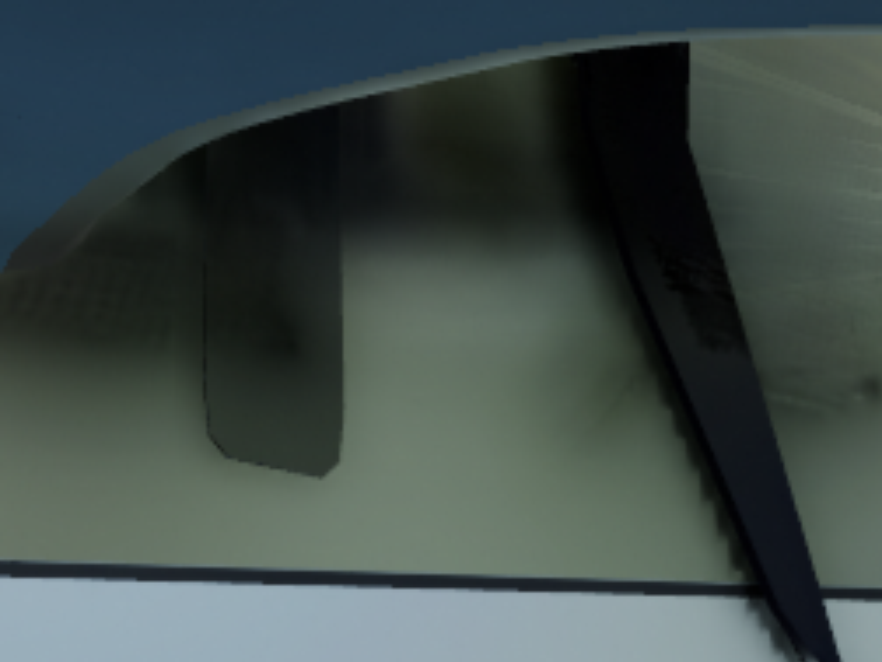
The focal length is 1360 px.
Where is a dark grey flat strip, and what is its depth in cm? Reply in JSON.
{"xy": [295, 190], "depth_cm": 27.3}
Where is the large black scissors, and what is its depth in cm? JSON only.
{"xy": [638, 190], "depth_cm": 29.3}
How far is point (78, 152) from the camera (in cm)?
19.9
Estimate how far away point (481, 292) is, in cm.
28.6
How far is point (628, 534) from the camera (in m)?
0.286
